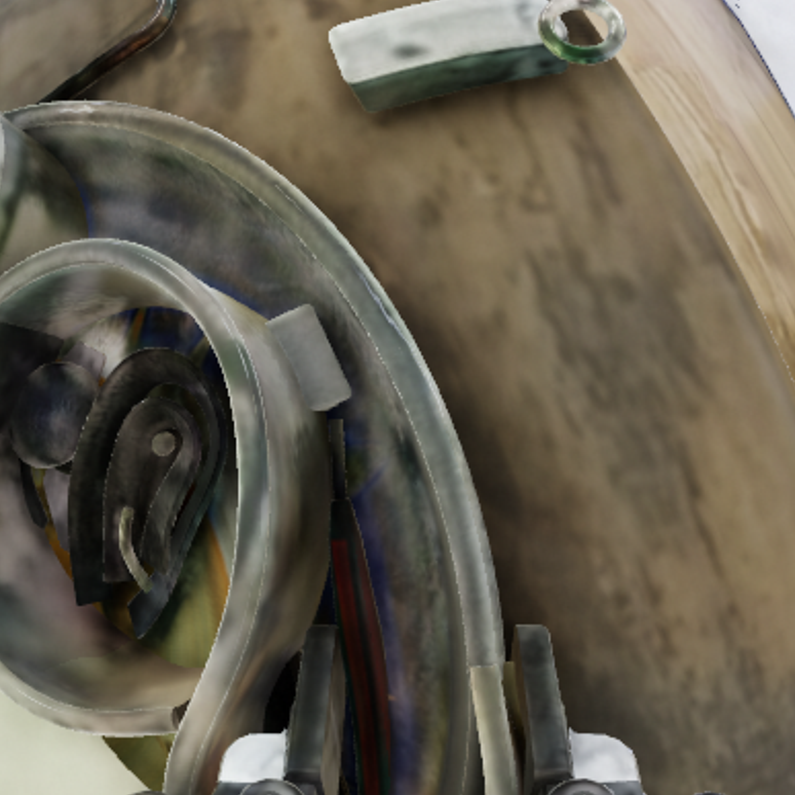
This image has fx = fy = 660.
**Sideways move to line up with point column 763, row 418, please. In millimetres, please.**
right 76

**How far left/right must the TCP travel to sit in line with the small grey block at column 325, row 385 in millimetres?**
left 20

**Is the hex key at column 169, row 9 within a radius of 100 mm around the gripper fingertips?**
no

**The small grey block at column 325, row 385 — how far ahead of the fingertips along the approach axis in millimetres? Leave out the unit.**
19

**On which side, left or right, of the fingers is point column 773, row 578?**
right

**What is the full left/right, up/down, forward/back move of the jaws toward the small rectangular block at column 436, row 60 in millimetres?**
right 2, up 114, forward 68

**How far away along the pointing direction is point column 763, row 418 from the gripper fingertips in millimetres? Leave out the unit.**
27

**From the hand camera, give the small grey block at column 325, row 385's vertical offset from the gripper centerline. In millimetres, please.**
up 53

